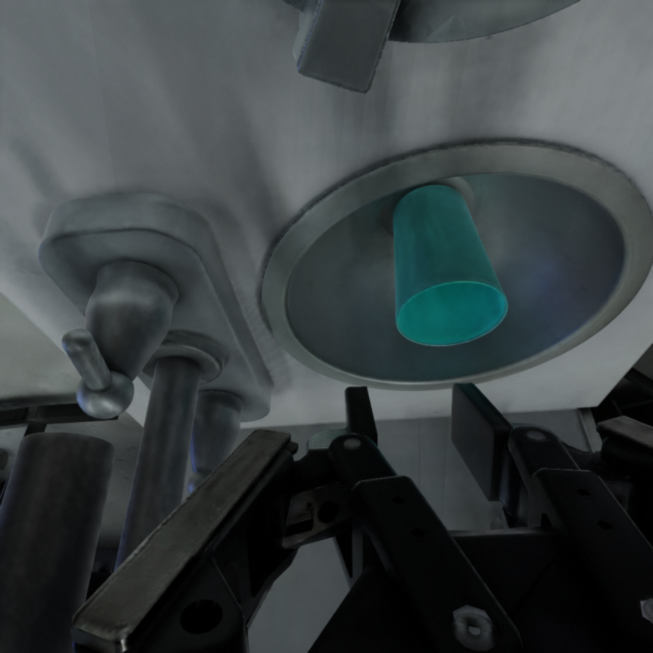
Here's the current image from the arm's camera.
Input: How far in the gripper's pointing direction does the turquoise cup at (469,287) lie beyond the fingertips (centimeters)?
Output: The gripper's remaining advance to be level with the turquoise cup at (469,287) is 8.0 cm.
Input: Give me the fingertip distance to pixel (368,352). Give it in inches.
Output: Pixel (368,352) lies roughly 4.2 in from the fingertips.
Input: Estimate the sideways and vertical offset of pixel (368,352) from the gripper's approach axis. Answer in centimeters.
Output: To center pixel (368,352) on the tool axis, the gripper moves 0.1 cm left and 1.4 cm down.
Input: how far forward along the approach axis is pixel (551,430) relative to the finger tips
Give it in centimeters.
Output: In the gripper's forward direction, the gap from the tips to pixel (551,430) measures 12.3 cm.
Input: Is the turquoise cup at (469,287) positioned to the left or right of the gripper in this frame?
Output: To center on the turquoise cup at (469,287), the arm must translate right.
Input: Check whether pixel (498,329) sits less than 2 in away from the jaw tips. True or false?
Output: False
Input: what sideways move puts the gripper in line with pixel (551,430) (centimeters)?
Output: Measured left/right from the fingertips, pixel (551,430) sits 12.0 cm right.
